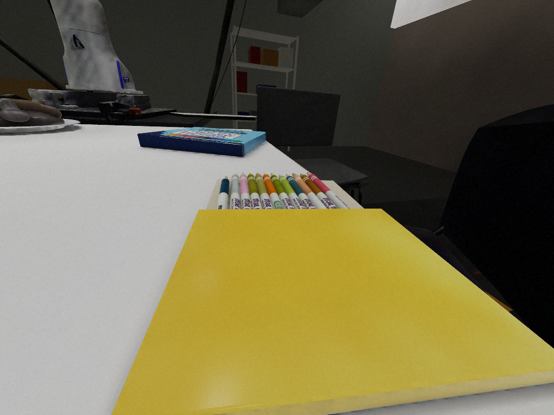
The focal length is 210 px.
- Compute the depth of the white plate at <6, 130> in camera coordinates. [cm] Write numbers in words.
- thirty-five centimetres
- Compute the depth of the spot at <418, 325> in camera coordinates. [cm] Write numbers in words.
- seven centimetres
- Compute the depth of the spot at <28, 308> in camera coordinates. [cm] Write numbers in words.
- eight centimetres
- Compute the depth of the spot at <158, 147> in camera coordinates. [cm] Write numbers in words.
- thirty-two centimetres
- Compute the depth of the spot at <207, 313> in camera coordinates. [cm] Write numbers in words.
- seven centimetres
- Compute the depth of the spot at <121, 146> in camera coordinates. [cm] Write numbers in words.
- thirty-two centimetres
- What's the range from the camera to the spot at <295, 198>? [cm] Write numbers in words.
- sixteen centimetres
